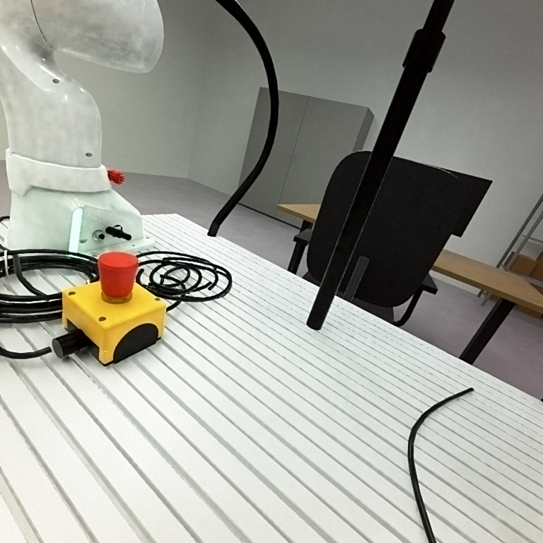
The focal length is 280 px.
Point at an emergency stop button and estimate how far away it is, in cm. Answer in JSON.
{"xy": [113, 316], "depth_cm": 27.1}
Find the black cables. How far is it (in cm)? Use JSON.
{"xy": [227, 288], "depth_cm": 40.5}
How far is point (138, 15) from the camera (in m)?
0.334
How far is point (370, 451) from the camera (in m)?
0.276
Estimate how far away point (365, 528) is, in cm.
21.4
